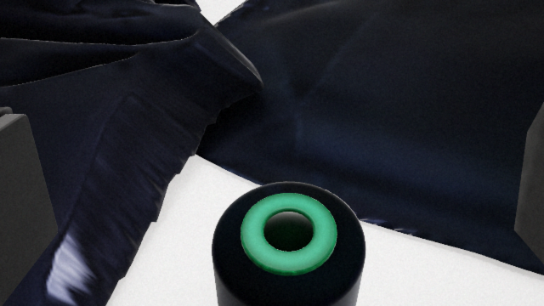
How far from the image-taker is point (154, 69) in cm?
28.0

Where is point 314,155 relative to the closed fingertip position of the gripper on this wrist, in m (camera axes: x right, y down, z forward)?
(0.028, -0.001, 0.234)

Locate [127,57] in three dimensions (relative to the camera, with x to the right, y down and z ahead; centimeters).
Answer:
(-9.6, -6.3, 29.2)

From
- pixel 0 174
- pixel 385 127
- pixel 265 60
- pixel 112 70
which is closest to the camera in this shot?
pixel 0 174

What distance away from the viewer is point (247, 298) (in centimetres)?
12.6

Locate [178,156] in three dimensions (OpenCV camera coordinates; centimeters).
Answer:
(-6.1, 0.2, 28.9)

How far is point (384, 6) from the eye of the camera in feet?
1.457

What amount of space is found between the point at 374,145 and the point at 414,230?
6.6 centimetres

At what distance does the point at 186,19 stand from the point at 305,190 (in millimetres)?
202

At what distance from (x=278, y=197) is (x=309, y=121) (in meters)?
0.184

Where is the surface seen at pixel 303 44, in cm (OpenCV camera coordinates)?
(2.8, -9.6, 39.3)

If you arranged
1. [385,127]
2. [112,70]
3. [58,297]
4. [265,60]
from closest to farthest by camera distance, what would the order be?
1. [58,297]
2. [112,70]
3. [385,127]
4. [265,60]

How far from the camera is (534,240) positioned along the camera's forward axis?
71 millimetres

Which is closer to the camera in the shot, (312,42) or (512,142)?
(512,142)

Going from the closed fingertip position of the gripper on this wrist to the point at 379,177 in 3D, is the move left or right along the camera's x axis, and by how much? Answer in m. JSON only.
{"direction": "right", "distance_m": 0.069}

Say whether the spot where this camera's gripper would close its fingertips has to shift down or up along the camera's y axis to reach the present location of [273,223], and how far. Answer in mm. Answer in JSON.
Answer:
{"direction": "down", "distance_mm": 19}

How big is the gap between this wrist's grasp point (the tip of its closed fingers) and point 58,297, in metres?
0.189

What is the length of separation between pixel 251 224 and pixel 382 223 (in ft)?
0.496

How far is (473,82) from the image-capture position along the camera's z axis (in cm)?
31.9

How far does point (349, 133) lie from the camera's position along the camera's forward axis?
313 millimetres

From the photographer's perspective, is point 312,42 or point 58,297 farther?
point 312,42

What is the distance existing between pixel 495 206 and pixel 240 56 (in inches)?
7.68

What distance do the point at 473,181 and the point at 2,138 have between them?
0.270 meters

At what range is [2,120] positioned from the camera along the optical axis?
6.7cm

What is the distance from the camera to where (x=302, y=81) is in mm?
354

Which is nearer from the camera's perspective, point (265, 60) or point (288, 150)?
point (288, 150)

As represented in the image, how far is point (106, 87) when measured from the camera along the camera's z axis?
0.274 metres
